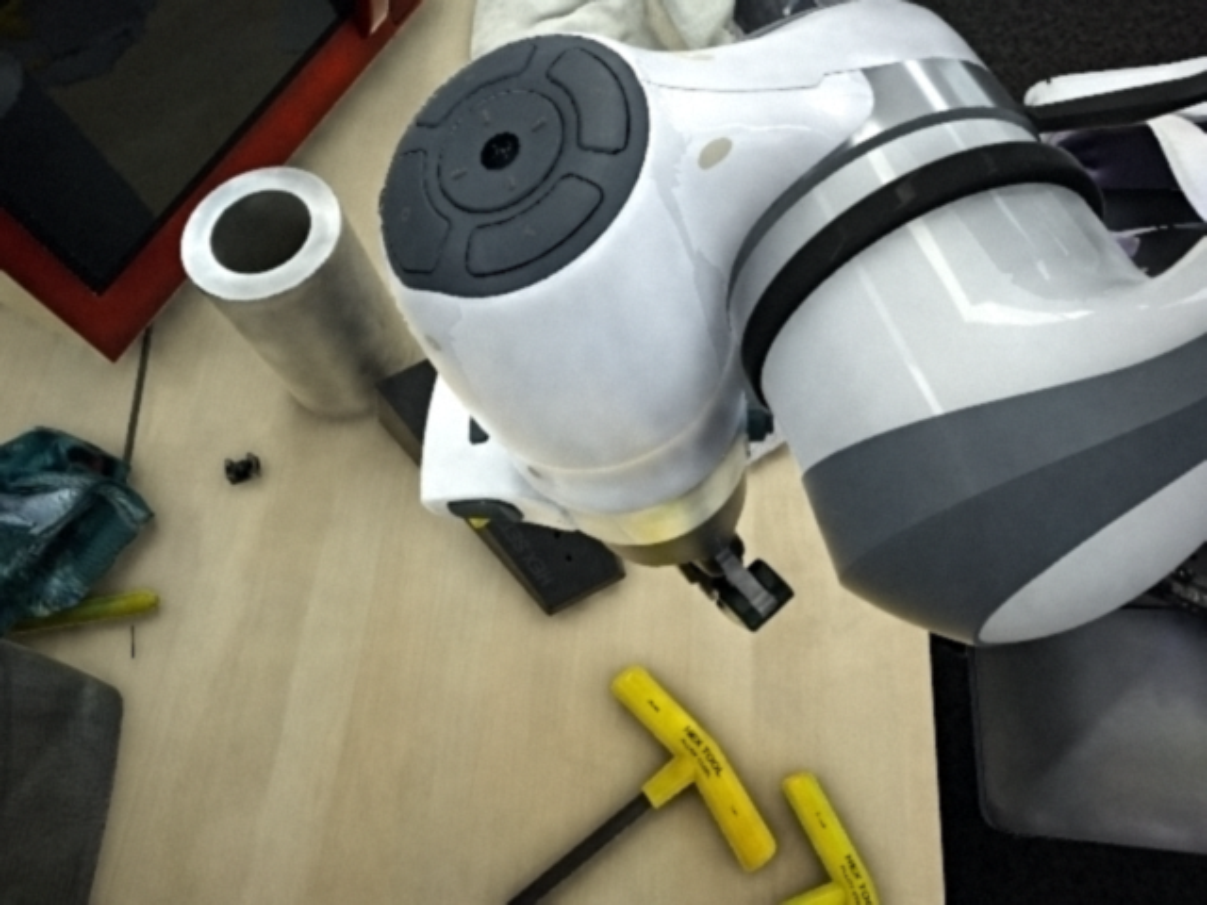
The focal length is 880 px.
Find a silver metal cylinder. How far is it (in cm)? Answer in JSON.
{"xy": [338, 330], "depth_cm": 56.7}
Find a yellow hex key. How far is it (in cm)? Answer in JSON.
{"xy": [68, 617], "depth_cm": 59.7}
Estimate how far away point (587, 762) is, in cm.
54.1
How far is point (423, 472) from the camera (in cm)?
35.0
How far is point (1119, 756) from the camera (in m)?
0.623
